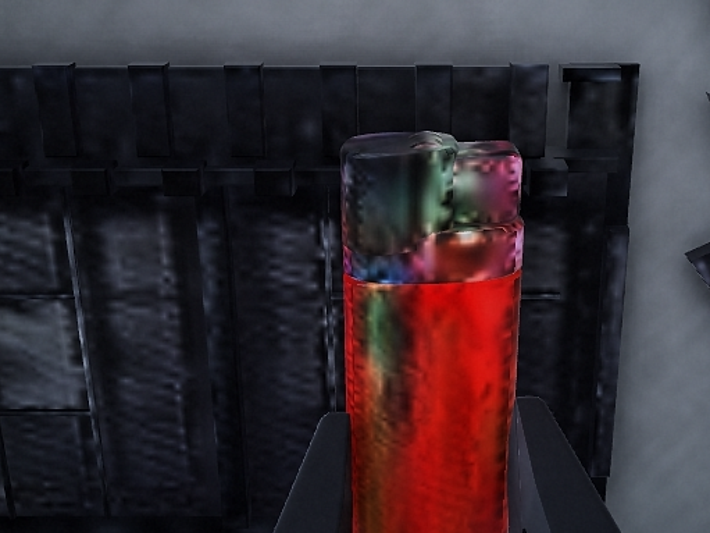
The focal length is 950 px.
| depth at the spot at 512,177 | 0.106 metres |
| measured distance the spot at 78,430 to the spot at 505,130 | 0.084 metres |
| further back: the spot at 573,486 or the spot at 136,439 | The spot at 136,439 |
